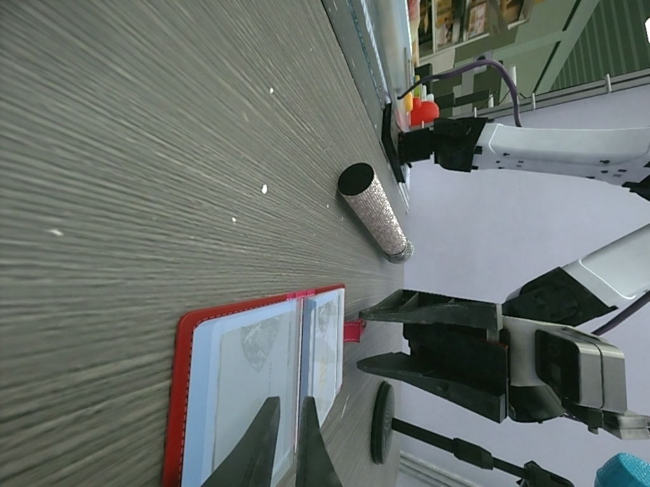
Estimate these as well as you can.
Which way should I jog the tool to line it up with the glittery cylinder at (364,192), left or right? right
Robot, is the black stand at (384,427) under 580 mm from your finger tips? Yes.
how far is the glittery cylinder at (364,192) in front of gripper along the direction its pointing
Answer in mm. 81
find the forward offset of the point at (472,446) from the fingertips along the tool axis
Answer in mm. 189
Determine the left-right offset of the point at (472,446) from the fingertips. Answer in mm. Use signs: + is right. +224
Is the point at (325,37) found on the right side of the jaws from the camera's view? Yes.
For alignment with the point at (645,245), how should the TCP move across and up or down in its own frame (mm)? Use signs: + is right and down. [+367, -95]
